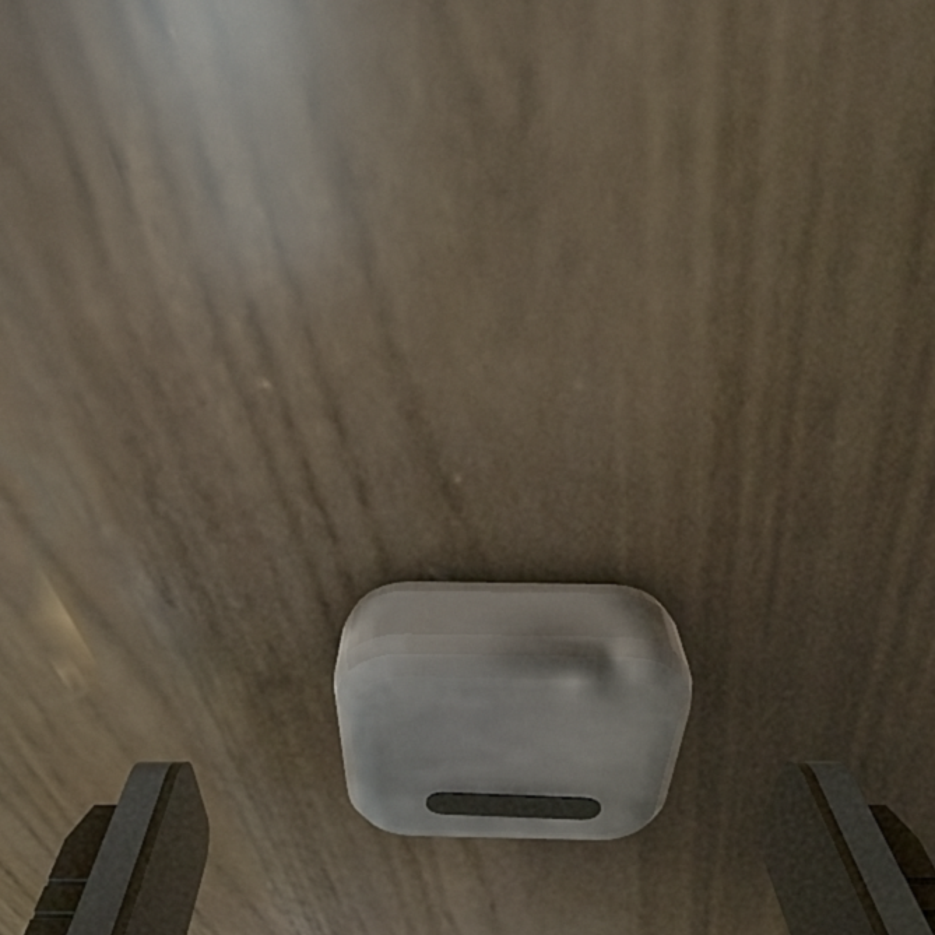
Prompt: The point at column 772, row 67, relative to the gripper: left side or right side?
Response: right

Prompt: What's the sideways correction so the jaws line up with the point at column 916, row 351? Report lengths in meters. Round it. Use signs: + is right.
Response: +0.05

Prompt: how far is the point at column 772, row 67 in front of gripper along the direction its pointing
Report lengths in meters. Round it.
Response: 0.02

